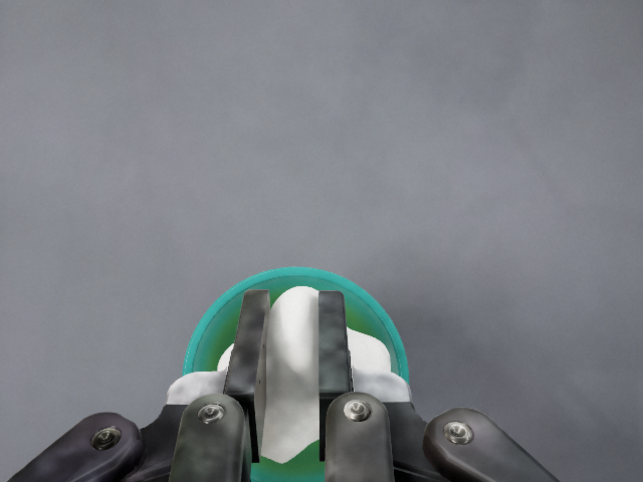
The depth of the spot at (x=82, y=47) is 28.6 centimetres.
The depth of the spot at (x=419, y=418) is 12.1 centimetres.
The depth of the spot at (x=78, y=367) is 25.1 centimetres.
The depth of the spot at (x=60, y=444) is 11.0 centimetres.
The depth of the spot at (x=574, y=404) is 25.1 centimetres.
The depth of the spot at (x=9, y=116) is 27.6 centimetres.
